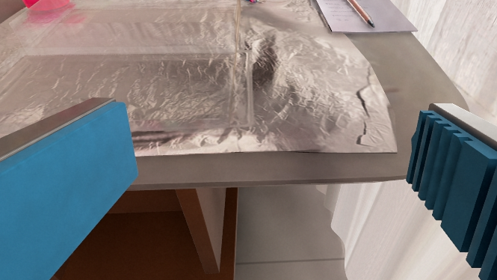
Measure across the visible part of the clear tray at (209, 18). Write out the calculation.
Actual size ≈ 20.6 cm
Opposite edges: (23, 12), (240, 16)
Apparent size = √((240 - 23)² + (16 - 12)²) = 217 px
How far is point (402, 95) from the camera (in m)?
0.253
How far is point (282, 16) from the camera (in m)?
0.358
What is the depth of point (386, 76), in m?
0.273
